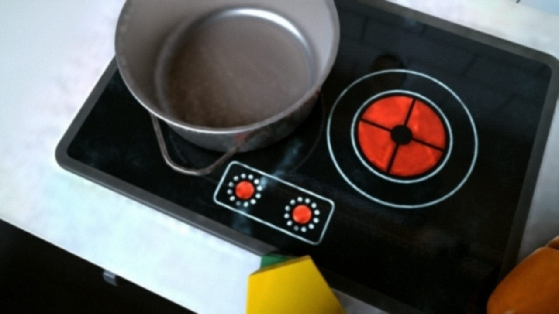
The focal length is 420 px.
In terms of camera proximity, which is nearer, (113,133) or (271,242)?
(271,242)

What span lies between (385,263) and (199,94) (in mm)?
154

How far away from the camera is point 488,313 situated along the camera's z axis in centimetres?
21.5

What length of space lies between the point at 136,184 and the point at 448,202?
18.6 cm

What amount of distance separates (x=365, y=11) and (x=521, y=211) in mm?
162

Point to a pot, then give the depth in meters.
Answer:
[277, 79], 0.275 meters

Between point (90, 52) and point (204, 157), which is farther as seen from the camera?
point (90, 52)

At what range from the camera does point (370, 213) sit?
24.6 cm

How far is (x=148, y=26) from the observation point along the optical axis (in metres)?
0.26

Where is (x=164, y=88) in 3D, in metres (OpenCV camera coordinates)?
(-0.075, -0.044, 0.275)

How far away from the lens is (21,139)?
271 millimetres

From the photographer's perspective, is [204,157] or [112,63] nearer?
[204,157]

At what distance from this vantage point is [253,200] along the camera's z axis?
25.0 cm

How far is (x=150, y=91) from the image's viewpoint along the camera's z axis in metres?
0.26

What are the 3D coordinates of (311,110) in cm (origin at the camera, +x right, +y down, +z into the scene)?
(1.9, -2.8, 25.8)

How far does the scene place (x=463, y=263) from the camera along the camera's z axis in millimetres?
236

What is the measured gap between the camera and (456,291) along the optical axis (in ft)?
0.76

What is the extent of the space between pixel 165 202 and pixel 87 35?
5.45 inches
